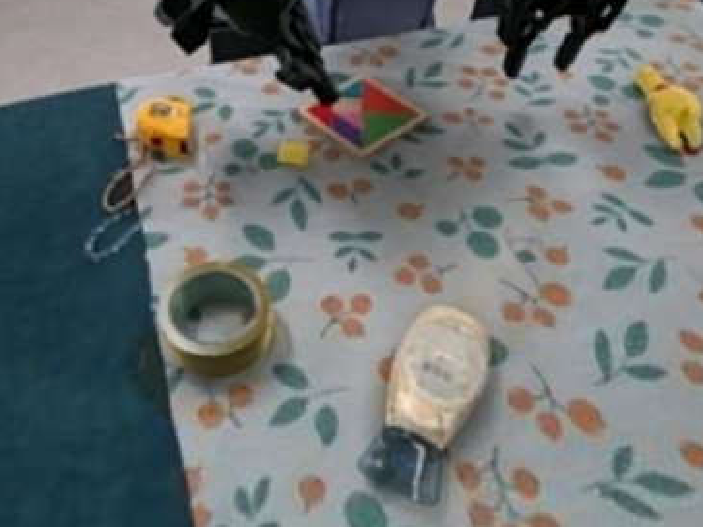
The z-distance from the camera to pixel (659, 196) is 63.7 centimetres.
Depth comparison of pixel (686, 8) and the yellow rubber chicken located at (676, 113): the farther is pixel (686, 8).
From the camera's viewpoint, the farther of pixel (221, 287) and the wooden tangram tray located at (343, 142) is the wooden tangram tray located at (343, 142).
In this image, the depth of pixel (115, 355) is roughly 42.8 centimetres.
